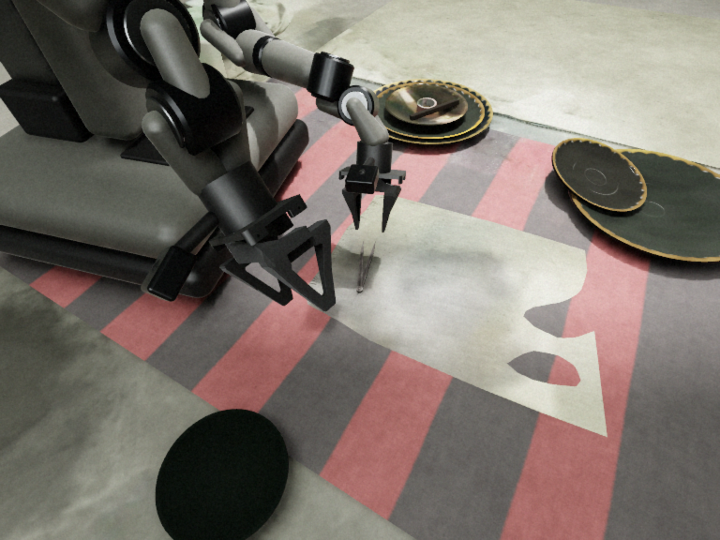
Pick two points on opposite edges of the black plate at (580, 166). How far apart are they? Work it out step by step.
Real span ≈ 20.9 cm
Opposite edges: (556, 146), (642, 204)
Span in the image = √((642 − 556)² + (204 − 146)²) = 104 px
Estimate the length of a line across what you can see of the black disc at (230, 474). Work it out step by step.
Real span ≈ 16.0 cm
Opposite edges: (158, 474), (287, 474)
Span in the image = 287 − 158 = 129 px
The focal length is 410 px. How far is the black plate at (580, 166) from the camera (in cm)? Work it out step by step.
Depth = focal length × real span / span in the image = 410 × 20.9 / 104 = 82.4 cm
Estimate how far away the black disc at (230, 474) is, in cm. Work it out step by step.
Depth = focal length × real span / span in the image = 410 × 16.0 / 129 = 50.9 cm
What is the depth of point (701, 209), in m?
0.826
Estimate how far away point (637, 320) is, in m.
0.674
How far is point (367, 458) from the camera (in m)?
0.544
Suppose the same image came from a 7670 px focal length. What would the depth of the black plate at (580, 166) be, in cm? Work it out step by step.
Depth = focal length × real span / span in the image = 7670 × 20.9 / 104 = 1541.4 cm
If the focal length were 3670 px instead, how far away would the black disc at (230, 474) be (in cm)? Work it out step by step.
Depth = focal length × real span / span in the image = 3670 × 16.0 / 129 = 455.2 cm
